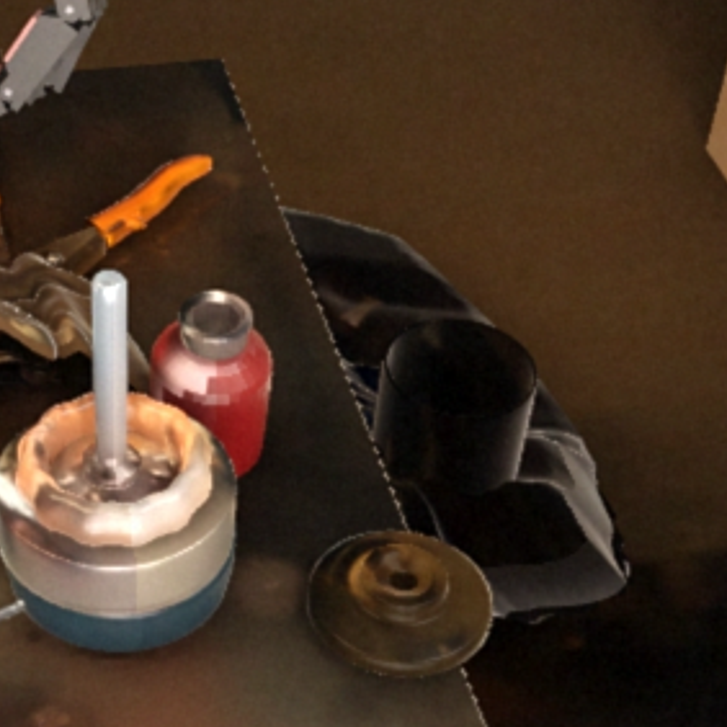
Query: For the round bronze disc at (436, 609) and the surface at (290, 184), whose distance to the camera is larger?
Result: surface at (290, 184)
Query: Need the farther of the orange handled cutters at (76, 253) and the round container at (104, 550) from the camera.
Result: orange handled cutters
Query: How far into the scene is the surface at (217, 710), counting from the camera? Use millimetres. Just the number.
Result: 887
Query: Find the distance between the surface at (37, 643) and the camera. Use millimetres. Just the number.
Result: 909
Query: I need the actual distance from the round container at (104, 550) to the orange handled cutters at (76, 253), not the on-screen one. Use millimetres. Just the number.
Result: 300
Query: Which is closest to the camera between the surface at (568, 676) and the surface at (357, 656)?
Result: surface at (357, 656)
Query: What's the range from the camera to the surface at (21, 315)? Use millimetres. Just the number.
Result: 1000
Query: Report the depth value at the surface at (563, 261). Use millimetres. Just the number.
Result: 2433
